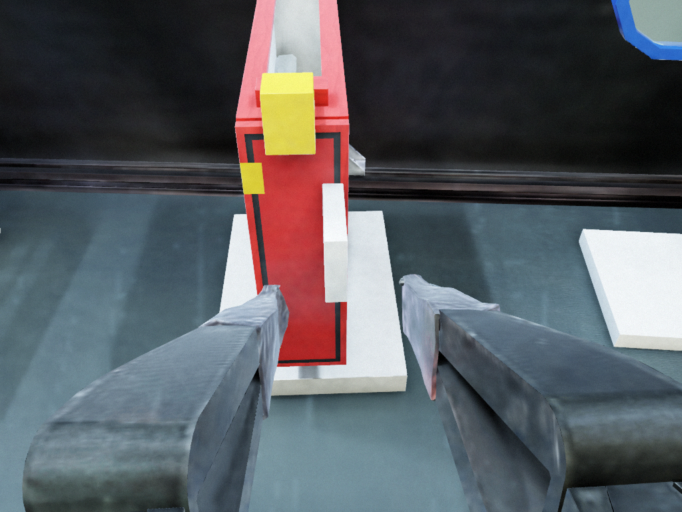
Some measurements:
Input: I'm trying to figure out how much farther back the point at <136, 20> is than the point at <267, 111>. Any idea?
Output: ~23.5 cm
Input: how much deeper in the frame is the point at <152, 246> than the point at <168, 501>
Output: ~36.4 cm
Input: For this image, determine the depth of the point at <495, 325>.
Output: ~11.1 cm
